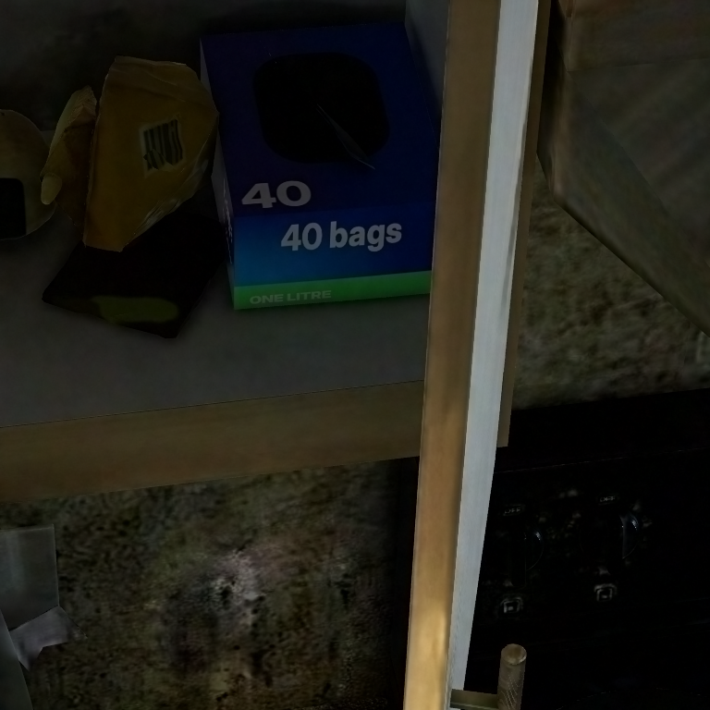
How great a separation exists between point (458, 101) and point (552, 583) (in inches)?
45.48

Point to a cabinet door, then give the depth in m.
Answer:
(492, 59), 1.059 m

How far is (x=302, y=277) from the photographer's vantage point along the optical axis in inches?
70.06

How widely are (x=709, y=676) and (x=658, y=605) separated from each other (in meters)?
0.087

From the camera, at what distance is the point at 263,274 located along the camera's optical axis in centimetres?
177.3

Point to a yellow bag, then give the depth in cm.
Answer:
(156,108), 176.7 cm

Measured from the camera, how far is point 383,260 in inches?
70.05

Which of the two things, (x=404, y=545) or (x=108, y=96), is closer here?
(x=108, y=96)

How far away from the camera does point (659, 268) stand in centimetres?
157.1

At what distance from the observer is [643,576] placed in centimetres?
220.6

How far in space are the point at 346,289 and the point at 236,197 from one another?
9.7 cm

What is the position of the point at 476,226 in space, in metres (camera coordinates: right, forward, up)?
(0.047, 1.118, 0.050)

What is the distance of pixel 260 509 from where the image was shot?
7.268 ft

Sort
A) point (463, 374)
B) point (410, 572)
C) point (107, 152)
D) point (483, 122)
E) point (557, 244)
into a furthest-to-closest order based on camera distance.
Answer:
point (410, 572) → point (557, 244) → point (107, 152) → point (463, 374) → point (483, 122)

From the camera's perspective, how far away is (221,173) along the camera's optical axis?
70.93 inches

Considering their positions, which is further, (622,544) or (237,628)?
(237,628)

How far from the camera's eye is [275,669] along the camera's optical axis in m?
2.356

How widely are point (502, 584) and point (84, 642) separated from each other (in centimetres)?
34.9

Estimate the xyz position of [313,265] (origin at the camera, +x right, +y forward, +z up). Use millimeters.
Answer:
(-25, 1774, 55)
